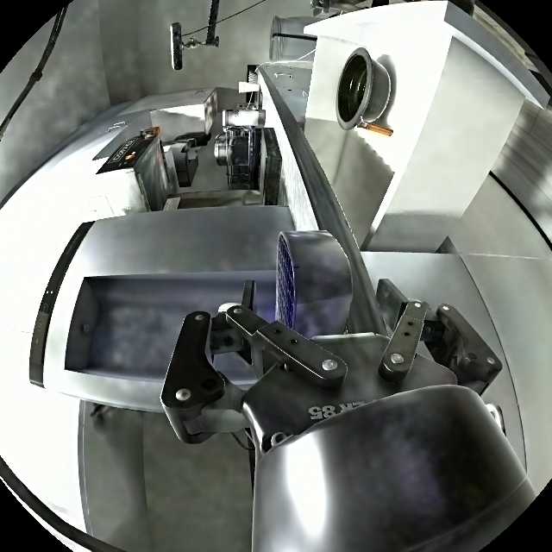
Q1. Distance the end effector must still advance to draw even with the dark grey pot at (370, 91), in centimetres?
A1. 22.2 cm

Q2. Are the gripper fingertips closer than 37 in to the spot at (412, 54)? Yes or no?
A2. Yes

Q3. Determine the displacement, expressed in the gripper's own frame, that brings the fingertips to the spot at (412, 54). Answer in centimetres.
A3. 19.9 cm right; 31.9 cm up; 18.9 cm forward

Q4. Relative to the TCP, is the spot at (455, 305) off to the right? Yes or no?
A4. Yes

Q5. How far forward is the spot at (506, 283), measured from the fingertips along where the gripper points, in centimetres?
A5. 5.3 cm

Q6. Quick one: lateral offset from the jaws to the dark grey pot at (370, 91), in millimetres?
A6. 128 mm right

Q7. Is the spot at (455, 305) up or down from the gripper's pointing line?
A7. Down

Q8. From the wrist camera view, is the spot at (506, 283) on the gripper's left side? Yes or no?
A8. No

